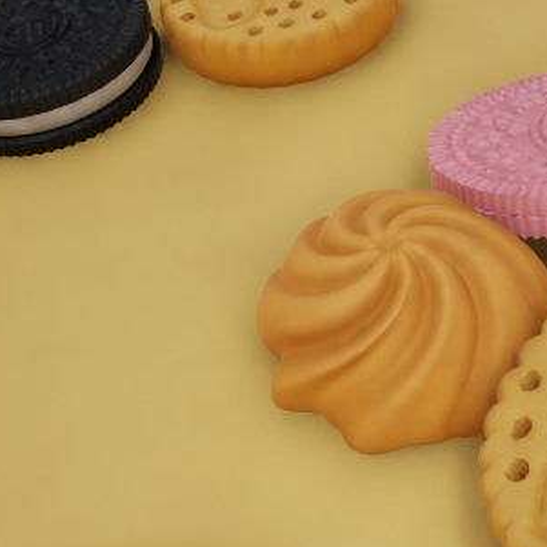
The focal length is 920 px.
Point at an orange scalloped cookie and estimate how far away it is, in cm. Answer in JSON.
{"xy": [369, 324], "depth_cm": 11.6}
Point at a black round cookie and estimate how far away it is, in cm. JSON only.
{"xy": [24, 44], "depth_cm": 17.4}
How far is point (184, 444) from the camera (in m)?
0.125
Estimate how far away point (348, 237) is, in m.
0.121
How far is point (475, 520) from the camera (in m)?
0.112
